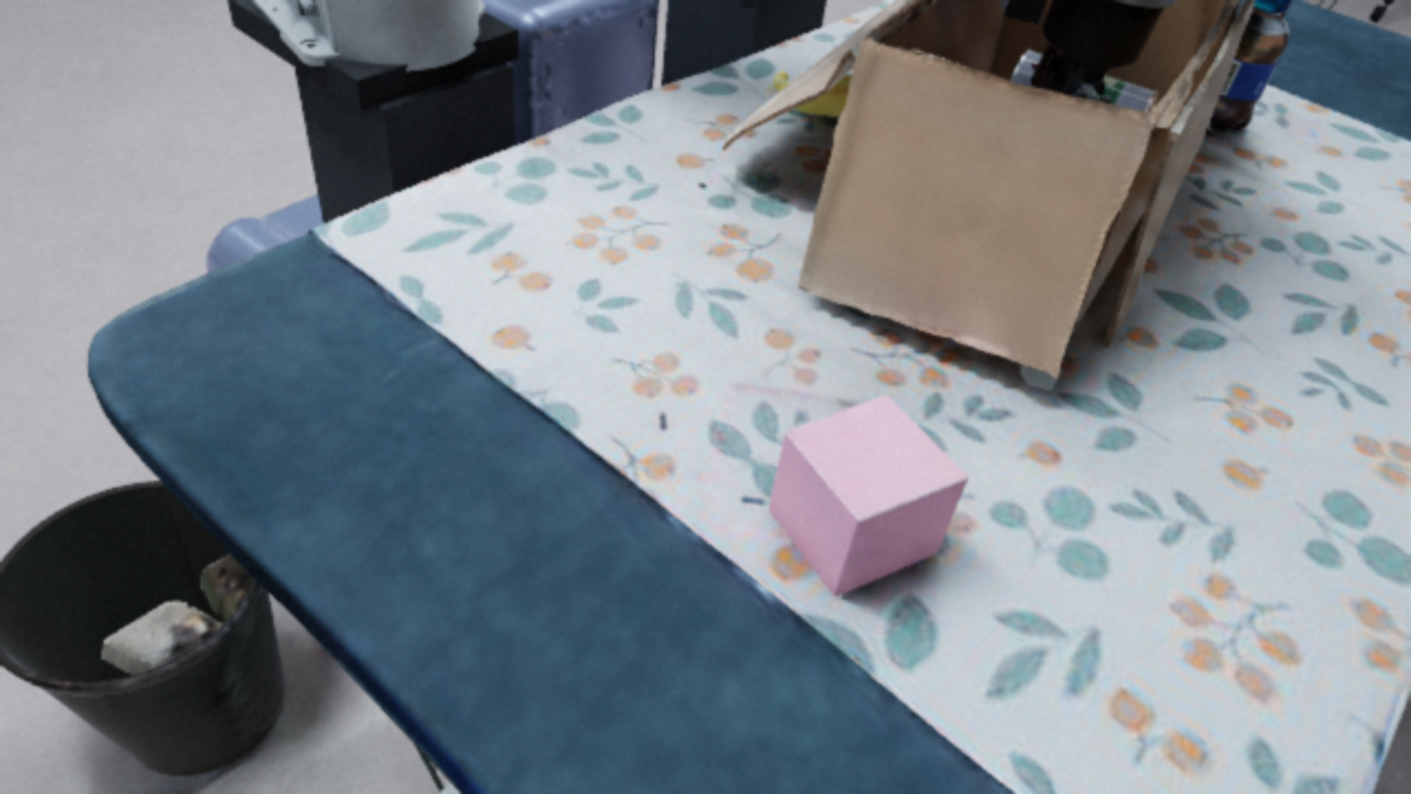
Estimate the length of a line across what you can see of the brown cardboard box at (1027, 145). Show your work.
Real span: about 28.2 cm
Edge pixels: (822, 59), (1170, 205)
Span in pixels = sqrt((1170 - 822)^2 + (205 - 59)^2) = 377 px
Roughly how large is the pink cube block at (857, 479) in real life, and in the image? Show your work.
Real span: about 9.6 cm
Edge pixels: (813, 421), (918, 559)
Span in pixels = sqrt((918 - 813)^2 + (559 - 421)^2) = 173 px
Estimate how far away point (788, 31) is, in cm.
123.9
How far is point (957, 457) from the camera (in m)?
0.616
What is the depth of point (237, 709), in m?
1.131
